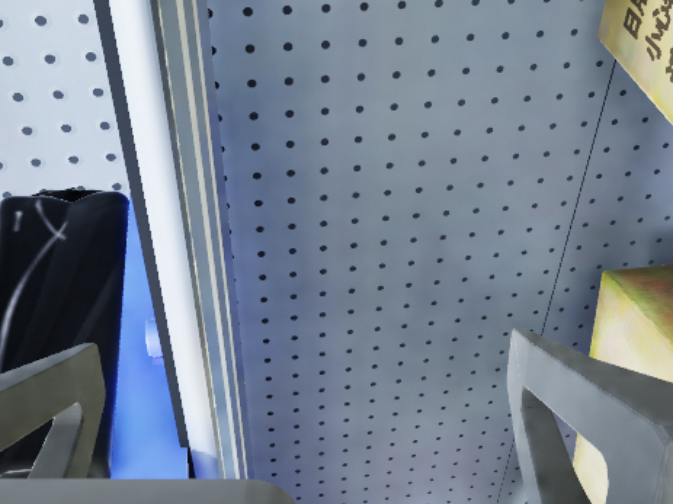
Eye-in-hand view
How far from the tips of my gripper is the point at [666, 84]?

33.1 centimeters

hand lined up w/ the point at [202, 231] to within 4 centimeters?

No

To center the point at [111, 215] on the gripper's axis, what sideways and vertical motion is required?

Left: 12.1 centimeters / down: 7.4 centimeters

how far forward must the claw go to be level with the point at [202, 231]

17.8 centimeters

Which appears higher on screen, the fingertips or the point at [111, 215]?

The point at [111, 215]

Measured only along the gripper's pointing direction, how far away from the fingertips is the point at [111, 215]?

25.9 centimeters

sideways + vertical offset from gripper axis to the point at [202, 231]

Left: 5.6 centimeters / down: 4.8 centimeters

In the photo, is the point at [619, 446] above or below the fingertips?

Below

